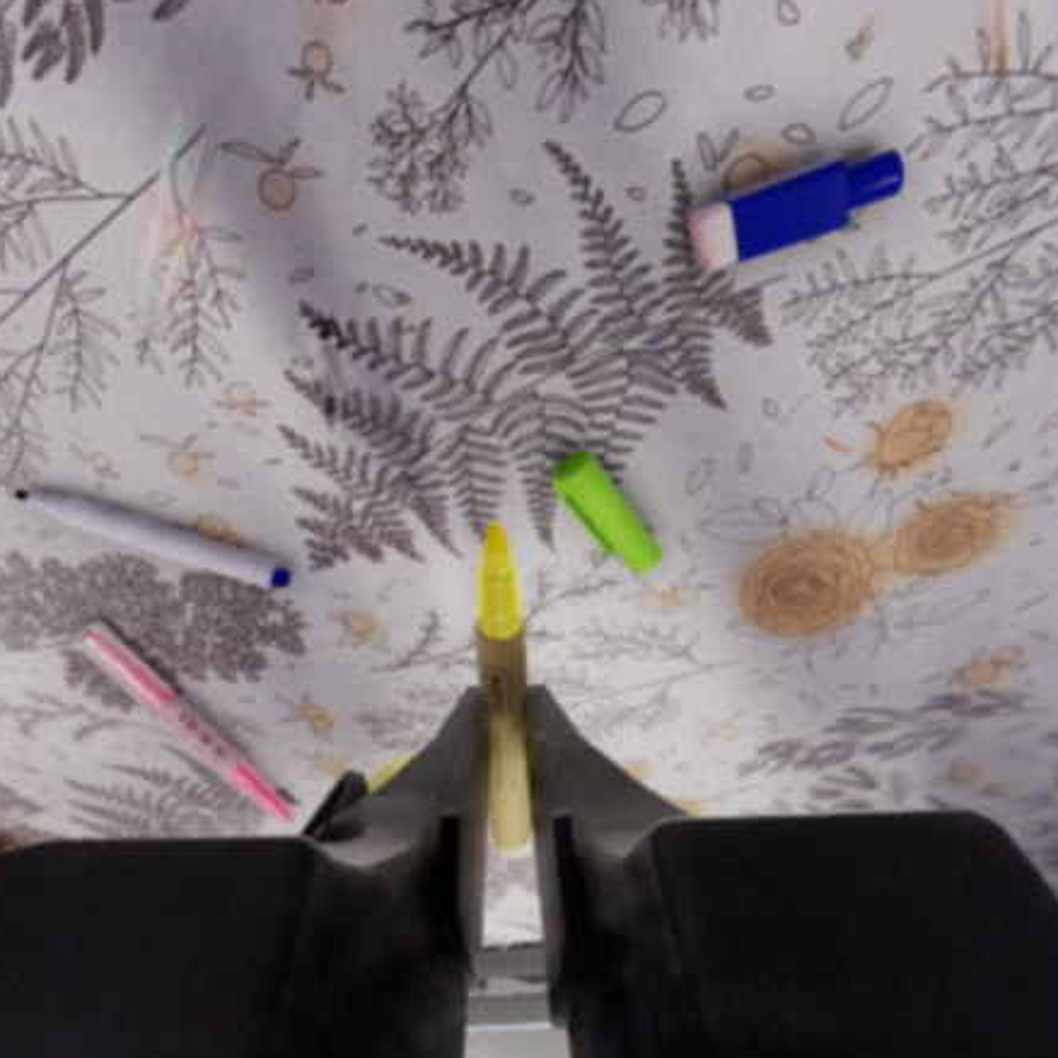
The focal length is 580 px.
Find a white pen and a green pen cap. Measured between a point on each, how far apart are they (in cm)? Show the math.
White pen: pixel (206, 559), depth ≈ 18.9 cm
Green pen cap: pixel (621, 537), depth ≈ 16.9 cm
Gap across the image ≈ 13.2 cm
Depth gap = 18.9 - 16.9 = 2.0 cm
Straight-line distance = sqrt(gap across the image^2 + depth gap^2) = sqrt(13.2^2 + 2.0^2) = 13.4 cm
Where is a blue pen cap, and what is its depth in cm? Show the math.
Position in the image: (754, 223)
Edge pixels: (786, 171), (808, 238)
Size in pixels = sqrt((808 - 786)^2 + (238 - 171)^2) = 71 px
Actual size ≈ 1.5 cm
Distance from the camera = focal length * actual size / size in pixels = 580 * 1.5 / 71 = 12.3 cm
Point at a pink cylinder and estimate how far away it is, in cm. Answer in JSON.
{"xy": [131, 677], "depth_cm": 22.5}
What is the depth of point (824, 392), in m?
0.153
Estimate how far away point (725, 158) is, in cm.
12.6
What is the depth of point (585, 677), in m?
0.221
